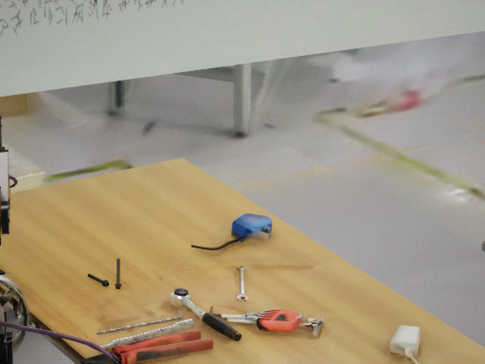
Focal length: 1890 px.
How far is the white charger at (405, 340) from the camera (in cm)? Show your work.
Actual size ≈ 4.5 cm
Opposite edges: (391, 339), (419, 342)
Size in the image = √((419 - 391)² + (342 - 339)²) = 28 px
Distance from the camera = focal length × actual size / size in the image = 1890 × 4.5 / 28 = 303.8 cm
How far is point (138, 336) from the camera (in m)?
3.069
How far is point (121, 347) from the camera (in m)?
3.016
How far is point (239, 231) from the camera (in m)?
3.436
